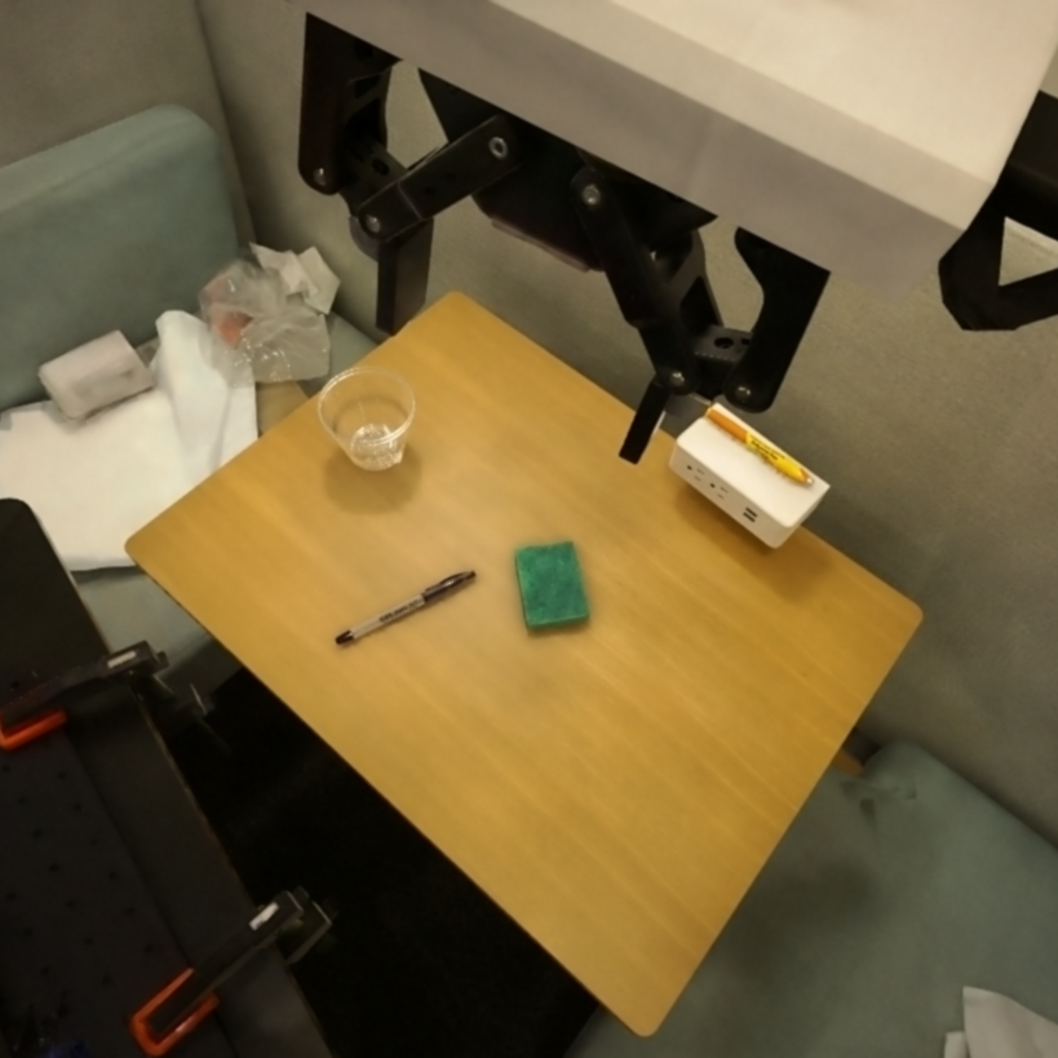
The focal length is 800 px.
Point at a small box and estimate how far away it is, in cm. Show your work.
Position in the image: (101, 385)
Opposite edges: (54, 400), (137, 355)
Size in pixels = sqrt((137 - 54)^2 + (400 - 355)^2) = 94 px
Real size ≈ 12.8 cm
Distance from the camera = focal length * real size / size in pixels = 800 * 12.8 / 94 = 108.9 cm
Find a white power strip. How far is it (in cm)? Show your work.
Position in the image: (734, 489)
Opposite edges: (687, 428), (804, 519)
Size in pixels = sqrt((804 - 687)^2 + (519 - 428)^2) = 148 px
Real size ≈ 14.4 cm
Distance from the camera = focal length * real size / size in pixels = 800 * 14.4 / 148 = 77.8 cm
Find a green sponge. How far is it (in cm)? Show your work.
Position in the image: (565, 602)
Opposite edges: (544, 544), (558, 625)
Size in pixels = sqrt((558 - 544)^2 + (625 - 544)^2) = 82 px
Real size ≈ 8.4 cm
Distance from the camera = focal length * real size / size in pixels = 800 * 8.4 / 82 = 82.0 cm
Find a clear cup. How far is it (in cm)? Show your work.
Position in the image: (349, 423)
Opposite edges: (317, 404), (416, 404)
Size in pixels = 416 - 317 = 99 px
Real size ≈ 9.6 cm
Distance from the camera = focal length * real size / size in pixels = 800 * 9.6 / 99 = 77.6 cm
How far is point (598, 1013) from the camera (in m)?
0.90
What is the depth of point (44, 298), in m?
1.09
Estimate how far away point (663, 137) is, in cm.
9.0
